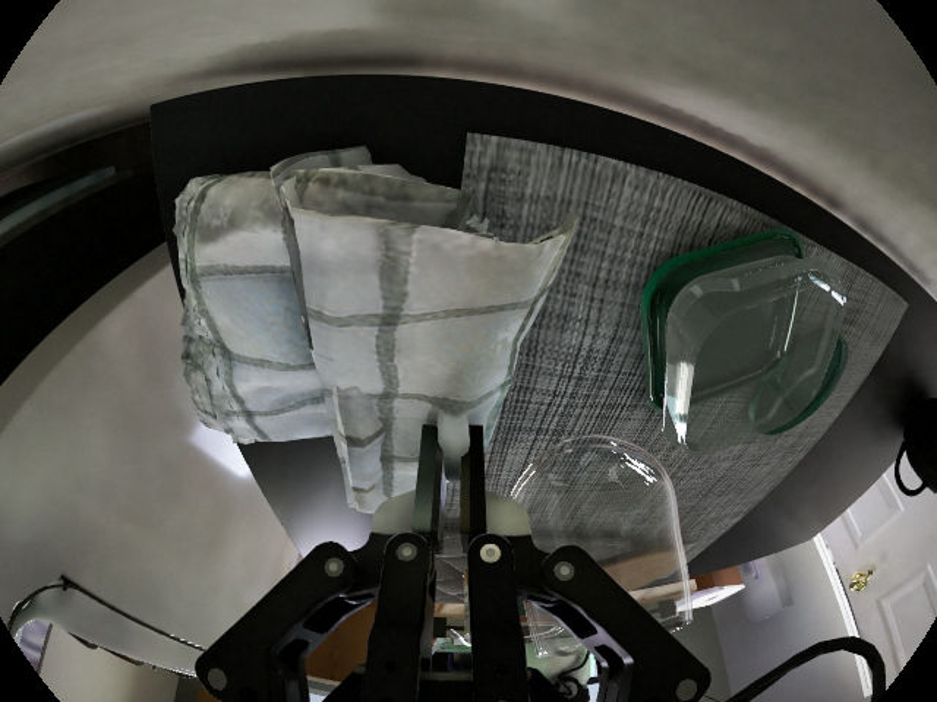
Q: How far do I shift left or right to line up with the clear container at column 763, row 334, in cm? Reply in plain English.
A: For the fingers to line up with the clear container, the hand should shift 14.9 cm to the right.
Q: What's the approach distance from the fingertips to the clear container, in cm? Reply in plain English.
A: In the pointing direction, the distance still to close between the jaws and the clear container is 3.9 cm.
